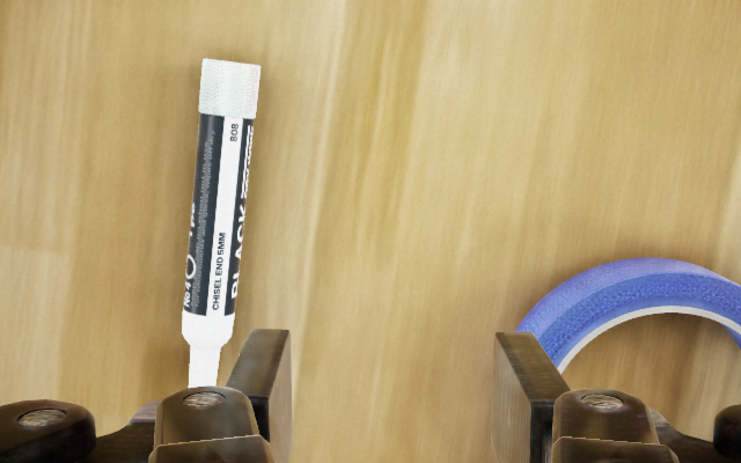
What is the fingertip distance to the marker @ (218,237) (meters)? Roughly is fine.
approx. 0.13 m

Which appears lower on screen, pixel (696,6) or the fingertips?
the fingertips

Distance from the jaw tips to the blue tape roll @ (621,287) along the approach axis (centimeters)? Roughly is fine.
approx. 11 cm

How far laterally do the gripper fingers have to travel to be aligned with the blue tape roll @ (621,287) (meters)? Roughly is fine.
right 0.07 m

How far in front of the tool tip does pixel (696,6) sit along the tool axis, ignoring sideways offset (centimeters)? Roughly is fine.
approx. 13 cm

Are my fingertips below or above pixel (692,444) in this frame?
above

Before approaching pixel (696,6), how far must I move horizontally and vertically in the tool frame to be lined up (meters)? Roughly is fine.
right 0.10 m; up 0.08 m

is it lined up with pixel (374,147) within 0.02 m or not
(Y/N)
N

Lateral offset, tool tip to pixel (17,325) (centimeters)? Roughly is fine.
left 13 cm

